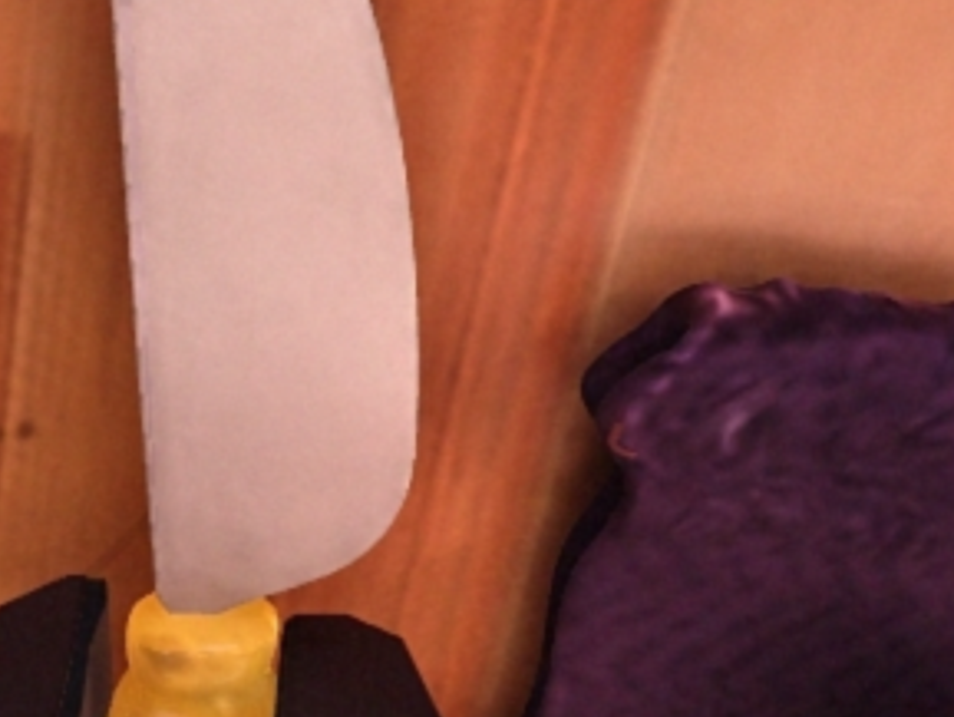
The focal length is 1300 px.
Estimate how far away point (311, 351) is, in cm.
11.0
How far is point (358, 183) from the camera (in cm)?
10.6
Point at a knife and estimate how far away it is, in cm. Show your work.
Pixel: (275, 104)
Edge pixels: (132, 284), (415, 282)
Size in the image = sqrt((415 - 132)^2 + (284 - 282)^2) = 283 px
Physical size ≈ 2.4 cm
Depth = focal length * physical size / size in the image = 1300 * 2.4 / 283 = 11.0 cm
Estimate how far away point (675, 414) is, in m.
0.128
